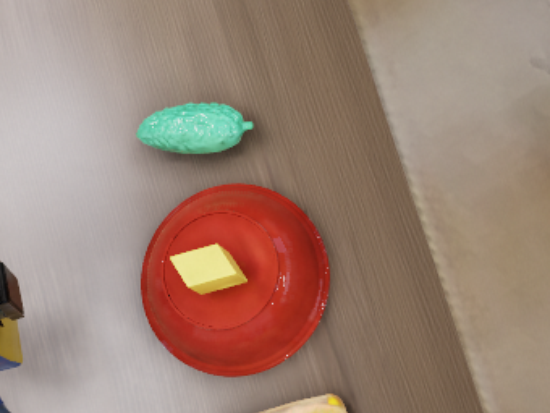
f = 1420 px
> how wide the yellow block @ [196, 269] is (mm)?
Approximately 42 mm
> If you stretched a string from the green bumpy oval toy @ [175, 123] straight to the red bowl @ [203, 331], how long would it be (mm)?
Approximately 174 mm
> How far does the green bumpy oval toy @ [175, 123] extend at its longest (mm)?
Approximately 95 mm
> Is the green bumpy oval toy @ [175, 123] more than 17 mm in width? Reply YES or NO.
YES
